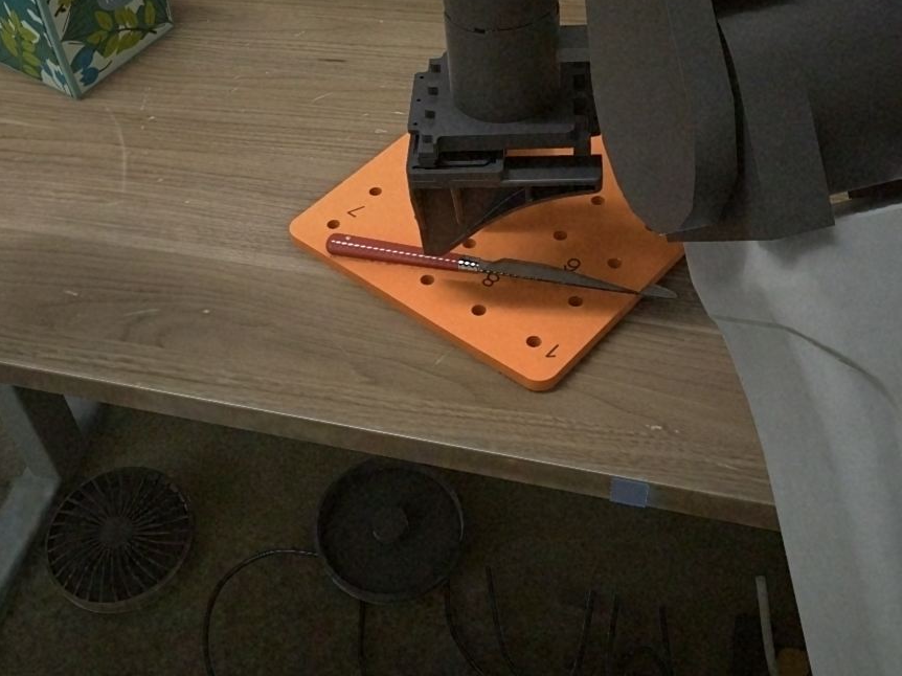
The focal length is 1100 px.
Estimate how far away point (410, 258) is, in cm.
66.4
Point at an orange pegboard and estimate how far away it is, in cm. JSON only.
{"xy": [527, 323], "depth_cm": 62.8}
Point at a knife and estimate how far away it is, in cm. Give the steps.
Location: (545, 271)
Edge pixels: (325, 242), (673, 292)
Size in pixels = √((673 − 325)² + (292 − 242)²) = 352 px
True size ≈ 20.9 cm
Distance = focal length × true size ÷ size in pixels = 1100 × 20.9 ÷ 352 = 65.3 cm
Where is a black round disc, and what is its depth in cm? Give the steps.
Location: (107, 542)
Edge pixels: (65, 596), (177, 483)
Size in pixels = √((177 − 65)² + (596 − 483)²) = 159 px
True size ≈ 20.7 cm
Distance = focal length × true size ÷ size in pixels = 1100 × 20.7 ÷ 159 = 143.2 cm
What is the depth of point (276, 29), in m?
0.88
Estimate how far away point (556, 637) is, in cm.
140.0
